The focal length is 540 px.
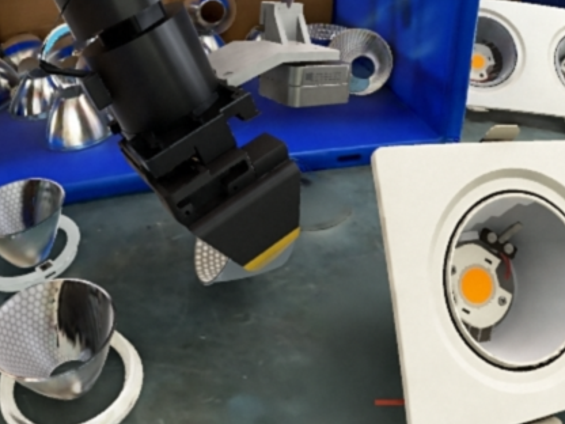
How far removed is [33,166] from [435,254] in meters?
0.36

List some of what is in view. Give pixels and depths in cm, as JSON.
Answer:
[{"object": "white fixture", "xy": [518, 50], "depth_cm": 59.6}]

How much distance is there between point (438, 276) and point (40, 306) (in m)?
0.22

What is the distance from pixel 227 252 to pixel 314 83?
10.3 cm

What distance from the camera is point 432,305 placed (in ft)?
0.79

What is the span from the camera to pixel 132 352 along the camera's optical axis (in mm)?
304

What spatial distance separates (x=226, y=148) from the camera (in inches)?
9.82

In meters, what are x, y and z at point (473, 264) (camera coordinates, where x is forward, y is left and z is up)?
(0.306, -0.114, -0.030)

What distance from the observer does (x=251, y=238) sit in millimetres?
262

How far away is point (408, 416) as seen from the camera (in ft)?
0.76

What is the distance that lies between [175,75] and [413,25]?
0.35 m

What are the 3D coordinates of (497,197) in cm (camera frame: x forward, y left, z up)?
(25.9, -10.9, 0.8)

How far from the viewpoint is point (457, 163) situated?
0.837 ft

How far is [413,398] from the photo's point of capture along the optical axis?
230mm

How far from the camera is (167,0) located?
2.103ft
